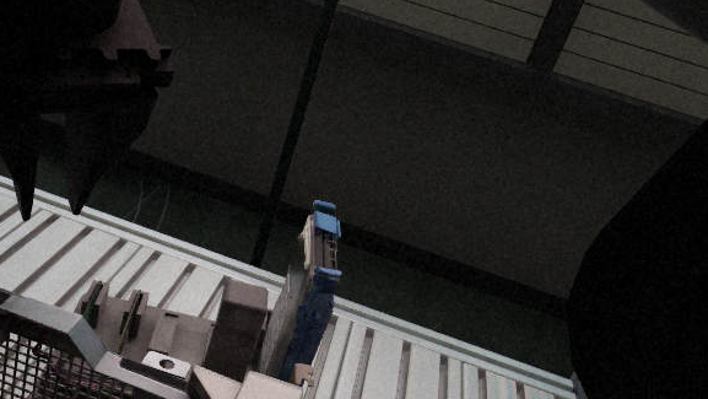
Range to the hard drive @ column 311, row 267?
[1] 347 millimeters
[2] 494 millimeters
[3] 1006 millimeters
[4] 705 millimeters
2
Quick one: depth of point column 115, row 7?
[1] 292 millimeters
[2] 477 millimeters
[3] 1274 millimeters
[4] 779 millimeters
1
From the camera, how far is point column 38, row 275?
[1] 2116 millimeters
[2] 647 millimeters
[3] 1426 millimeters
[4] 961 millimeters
2
